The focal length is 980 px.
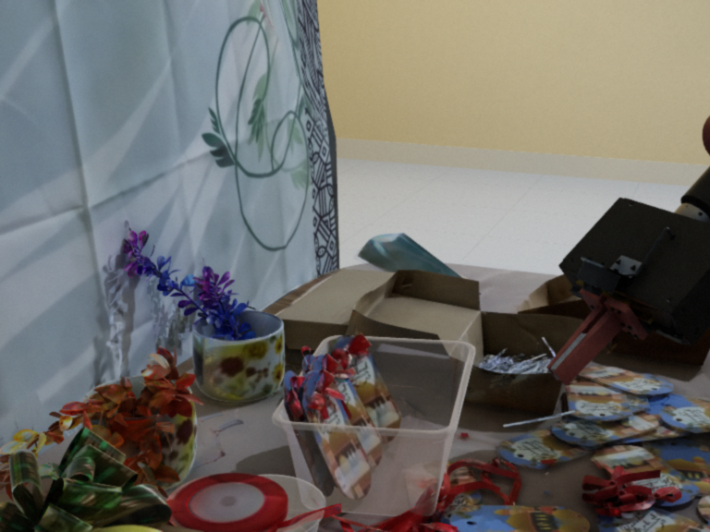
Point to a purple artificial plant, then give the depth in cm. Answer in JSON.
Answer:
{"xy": [207, 299], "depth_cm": 95.2}

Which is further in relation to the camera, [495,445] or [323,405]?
[495,445]

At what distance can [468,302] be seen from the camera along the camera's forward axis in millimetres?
1066

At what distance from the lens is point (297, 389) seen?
75.4 centimetres

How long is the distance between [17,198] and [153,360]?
0.187 metres

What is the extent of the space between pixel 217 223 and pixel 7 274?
350 mm

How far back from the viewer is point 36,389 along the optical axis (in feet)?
2.790

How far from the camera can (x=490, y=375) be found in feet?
2.983

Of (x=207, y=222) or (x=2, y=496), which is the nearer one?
(x=2, y=496)

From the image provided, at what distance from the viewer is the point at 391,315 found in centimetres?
102.3

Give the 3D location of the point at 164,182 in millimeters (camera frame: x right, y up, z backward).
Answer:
(-199, 87, -1031)

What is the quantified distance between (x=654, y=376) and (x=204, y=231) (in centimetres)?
51.5

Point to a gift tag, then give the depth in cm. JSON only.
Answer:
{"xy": [699, 417], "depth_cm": 89.5}

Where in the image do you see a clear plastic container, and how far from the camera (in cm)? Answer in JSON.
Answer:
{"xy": [408, 366], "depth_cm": 87.7}

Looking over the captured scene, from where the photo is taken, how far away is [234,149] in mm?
1168

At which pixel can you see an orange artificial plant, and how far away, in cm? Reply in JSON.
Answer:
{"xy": [173, 398], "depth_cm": 74.8}

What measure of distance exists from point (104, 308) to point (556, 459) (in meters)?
0.441

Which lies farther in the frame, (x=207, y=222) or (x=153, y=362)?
(x=207, y=222)

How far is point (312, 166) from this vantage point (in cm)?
138.7

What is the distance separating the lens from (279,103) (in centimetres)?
128.0

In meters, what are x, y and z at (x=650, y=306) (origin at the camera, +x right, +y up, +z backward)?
(0.235, -0.032, -0.767)
